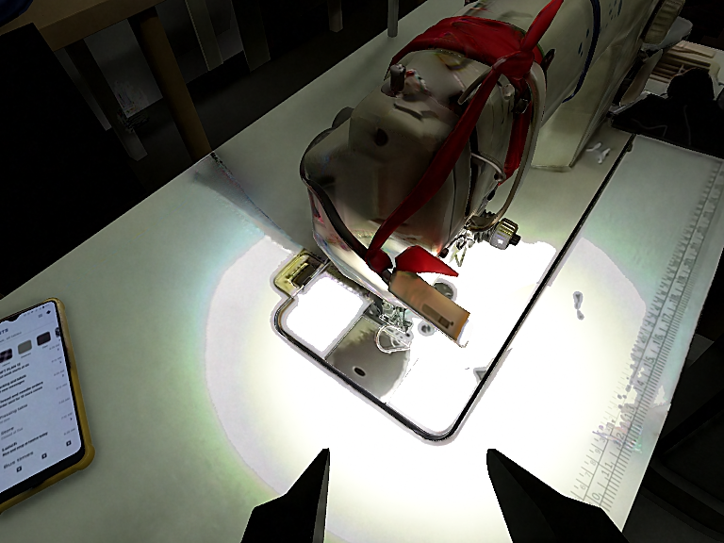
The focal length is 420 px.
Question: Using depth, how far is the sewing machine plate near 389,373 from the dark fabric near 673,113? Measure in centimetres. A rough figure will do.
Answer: 48

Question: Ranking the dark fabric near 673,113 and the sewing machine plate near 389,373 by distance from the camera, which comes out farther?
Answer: dark fabric

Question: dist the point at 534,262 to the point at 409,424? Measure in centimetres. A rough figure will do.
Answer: 20

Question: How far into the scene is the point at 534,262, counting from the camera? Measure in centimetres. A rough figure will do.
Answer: 40

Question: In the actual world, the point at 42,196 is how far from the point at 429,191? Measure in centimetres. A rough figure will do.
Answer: 101

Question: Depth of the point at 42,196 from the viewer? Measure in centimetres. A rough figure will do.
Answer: 89

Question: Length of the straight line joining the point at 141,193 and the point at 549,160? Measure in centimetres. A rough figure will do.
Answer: 100

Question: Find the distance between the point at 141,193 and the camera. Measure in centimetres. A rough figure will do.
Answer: 108

